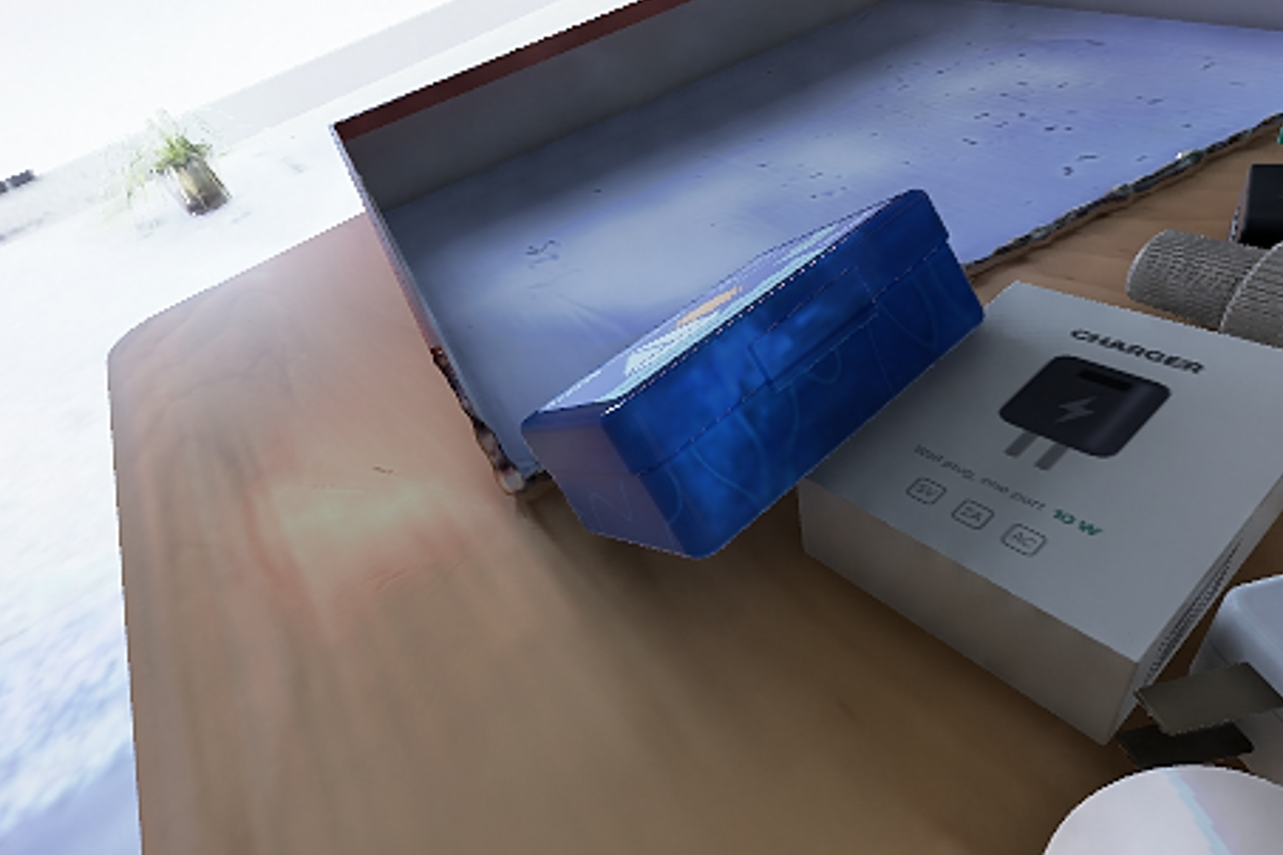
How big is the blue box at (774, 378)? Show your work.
Physical size ≈ 9.2 cm
Opposite edges: (577, 515), (954, 253)
Size in the image = √((954 − 577)² + (515 − 253)²) = 459 px
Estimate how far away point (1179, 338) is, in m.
0.134
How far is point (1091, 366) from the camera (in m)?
0.135
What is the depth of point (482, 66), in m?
0.338
